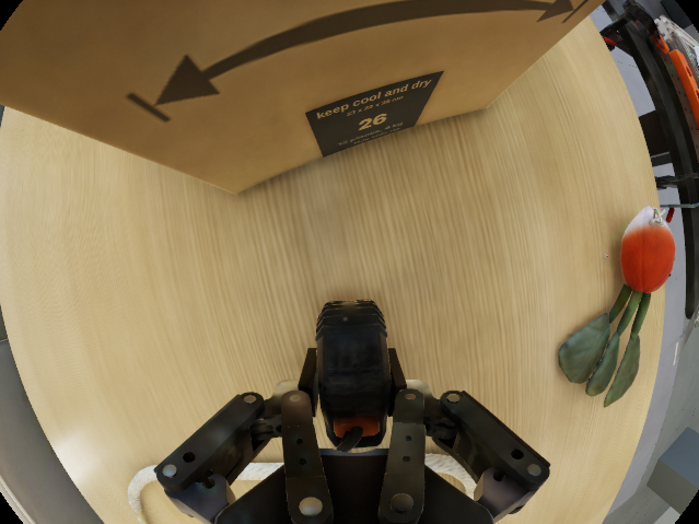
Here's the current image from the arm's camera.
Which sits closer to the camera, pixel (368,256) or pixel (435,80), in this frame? pixel (435,80)
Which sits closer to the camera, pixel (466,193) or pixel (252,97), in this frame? pixel (252,97)
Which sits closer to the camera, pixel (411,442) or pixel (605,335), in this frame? pixel (411,442)
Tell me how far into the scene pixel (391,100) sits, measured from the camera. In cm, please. 12.9 cm
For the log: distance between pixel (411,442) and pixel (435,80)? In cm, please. 15.7 cm
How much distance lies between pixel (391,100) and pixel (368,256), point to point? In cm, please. 10.3 cm
